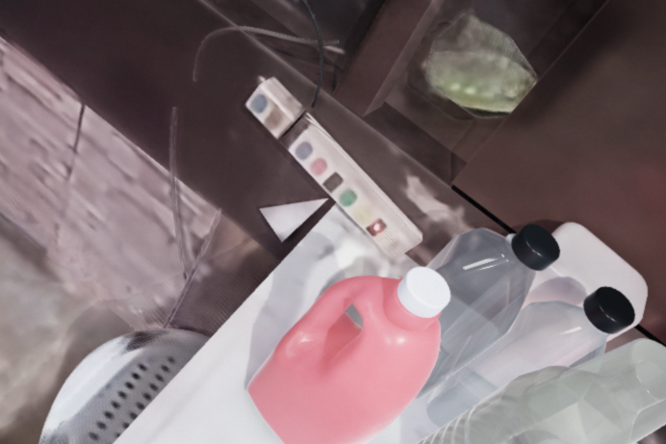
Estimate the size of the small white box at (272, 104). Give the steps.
Real span ≈ 6.5 cm
Endpoints: (257, 88), (292, 125)
Span in the image = √((292 - 257)² + (125 - 88)²) = 51 px
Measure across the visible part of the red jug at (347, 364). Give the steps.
Real span ≈ 12.3 cm
Endpoints: (298, 320), (401, 413)
Span in the image = √((401 - 298)² + (413 - 320)²) = 139 px
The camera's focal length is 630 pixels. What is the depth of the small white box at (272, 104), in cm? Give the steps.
Distance = focal length × real span / span in the image = 630 × 6.5 / 51 = 80.3 cm
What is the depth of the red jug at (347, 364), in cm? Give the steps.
Distance = focal length × real span / span in the image = 630 × 12.3 / 139 = 55.7 cm
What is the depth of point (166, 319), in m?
1.287
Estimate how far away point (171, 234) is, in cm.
114.1
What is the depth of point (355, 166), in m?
0.816
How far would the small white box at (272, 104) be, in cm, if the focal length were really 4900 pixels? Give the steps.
Distance = focal length × real span / span in the image = 4900 × 6.5 / 51 = 624.5 cm
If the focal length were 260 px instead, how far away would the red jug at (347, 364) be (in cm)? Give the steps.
Distance = focal length × real span / span in the image = 260 × 12.3 / 139 = 23.0 cm
